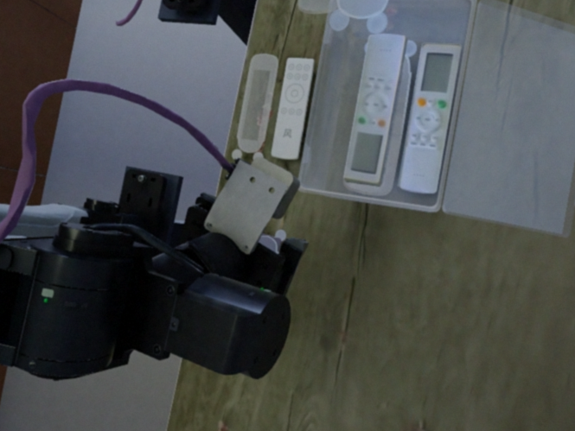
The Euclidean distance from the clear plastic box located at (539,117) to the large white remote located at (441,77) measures 13 centimetres.
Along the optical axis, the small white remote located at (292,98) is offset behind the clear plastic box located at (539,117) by 13 centimetres.
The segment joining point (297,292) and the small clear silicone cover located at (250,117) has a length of 28 centimetres.
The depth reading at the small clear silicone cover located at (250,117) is 68 centimetres.
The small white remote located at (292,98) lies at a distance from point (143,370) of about 128 centimetres.
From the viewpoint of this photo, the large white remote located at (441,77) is 57 centimetres away.
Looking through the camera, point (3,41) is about 152 centimetres away.
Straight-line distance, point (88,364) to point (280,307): 12 centimetres.
